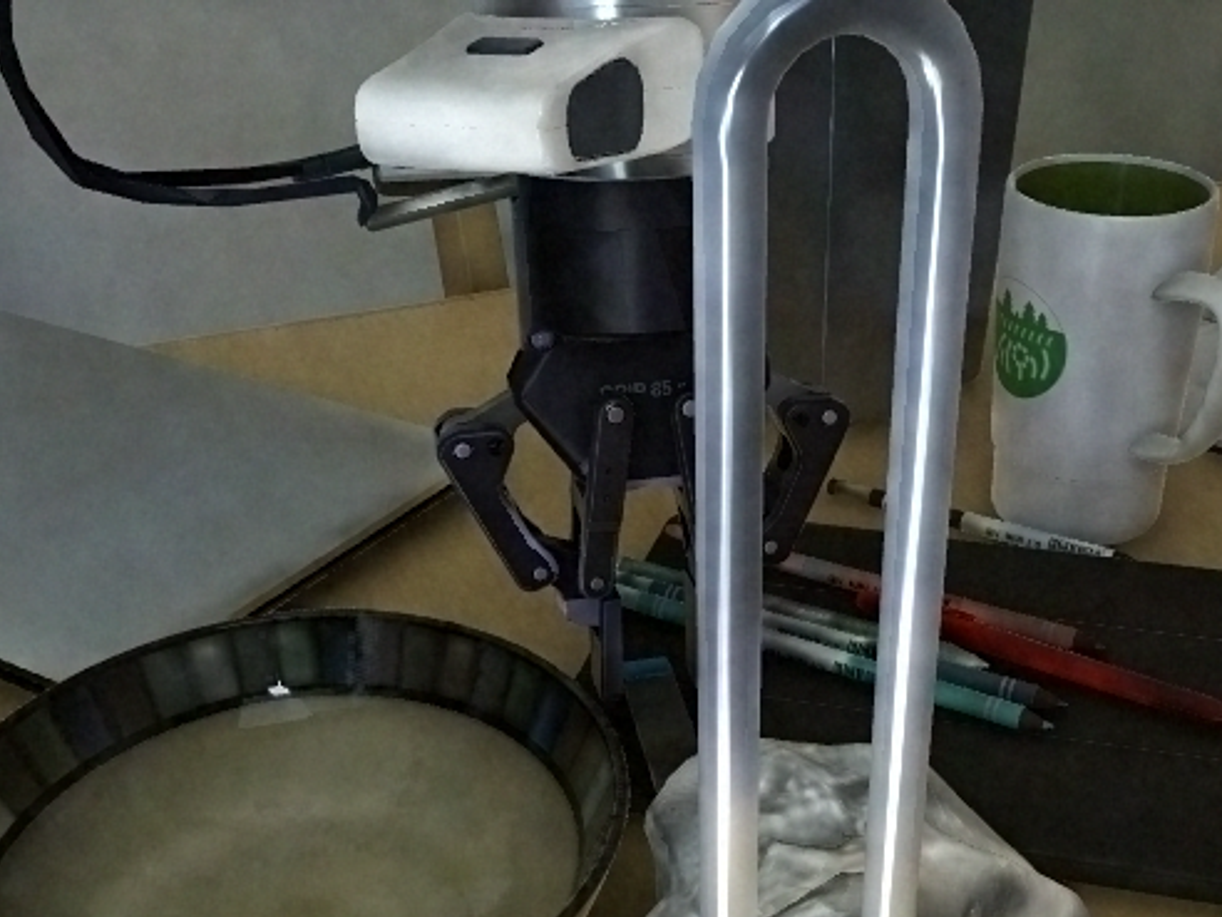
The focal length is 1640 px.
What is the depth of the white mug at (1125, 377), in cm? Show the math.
Physical size ≈ 16.1 cm
Edges: (1121, 541), (1132, 156)
Size in the image = √((1132 - 1121)² + (541 - 156)²) = 385 px
Distance = focal length × physical size / size in the image = 1640 × 16.1 / 385 = 68.6 cm
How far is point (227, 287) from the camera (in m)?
2.26
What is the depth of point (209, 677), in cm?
53.6
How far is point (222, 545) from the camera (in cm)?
66.6
